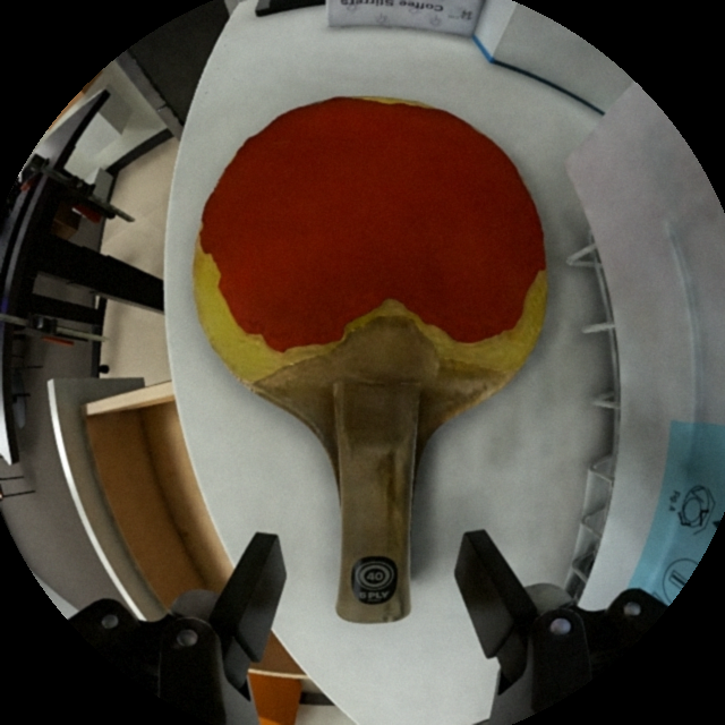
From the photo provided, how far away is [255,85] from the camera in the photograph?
0.106 meters

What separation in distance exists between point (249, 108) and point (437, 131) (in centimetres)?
11.9

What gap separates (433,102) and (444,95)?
1.5 cm

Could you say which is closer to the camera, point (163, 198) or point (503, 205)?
point (503, 205)

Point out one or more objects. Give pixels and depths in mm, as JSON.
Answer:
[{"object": "red paddle", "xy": [401, 289], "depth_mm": 88}]

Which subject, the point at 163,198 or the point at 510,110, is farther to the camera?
the point at 163,198

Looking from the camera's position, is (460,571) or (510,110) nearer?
(460,571)

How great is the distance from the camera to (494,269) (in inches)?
3.50

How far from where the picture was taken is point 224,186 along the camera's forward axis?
0.090 meters

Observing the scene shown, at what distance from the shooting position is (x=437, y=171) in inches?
3.59

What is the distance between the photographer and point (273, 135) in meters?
0.092

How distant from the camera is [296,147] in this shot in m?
0.091

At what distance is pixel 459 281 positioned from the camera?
88 mm

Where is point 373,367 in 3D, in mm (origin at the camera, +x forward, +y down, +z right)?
(89, 2, 4)

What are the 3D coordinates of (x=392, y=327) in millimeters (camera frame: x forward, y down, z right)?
(90, -12, 10)

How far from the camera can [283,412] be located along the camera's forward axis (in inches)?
3.97

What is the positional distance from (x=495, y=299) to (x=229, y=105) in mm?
203

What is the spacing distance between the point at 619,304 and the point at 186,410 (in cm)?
17.8
